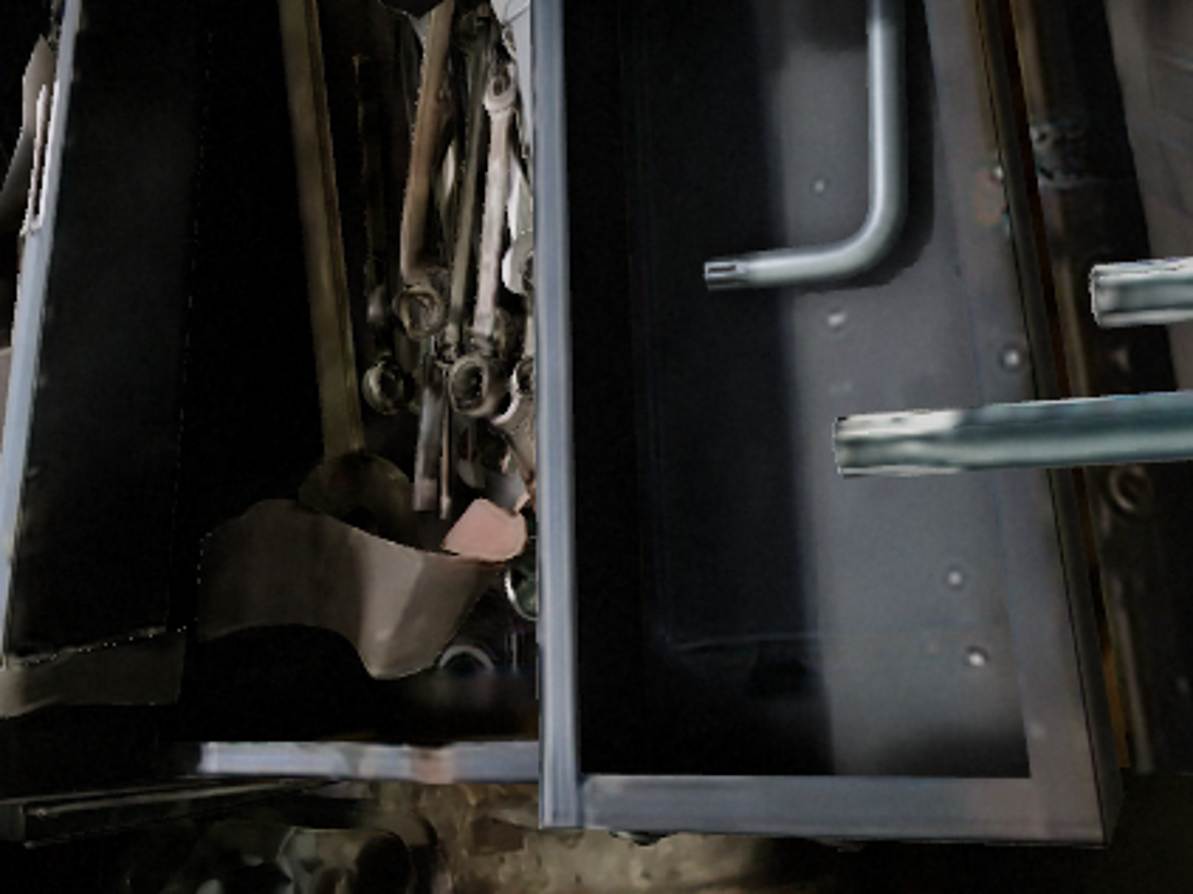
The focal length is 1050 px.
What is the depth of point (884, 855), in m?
0.692
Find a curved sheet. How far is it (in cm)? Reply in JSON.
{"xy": [274, 573], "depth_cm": 35.0}
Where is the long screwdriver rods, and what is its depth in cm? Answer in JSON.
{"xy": [946, 444], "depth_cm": 10.2}
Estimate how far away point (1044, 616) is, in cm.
16.6
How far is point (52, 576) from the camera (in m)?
0.302
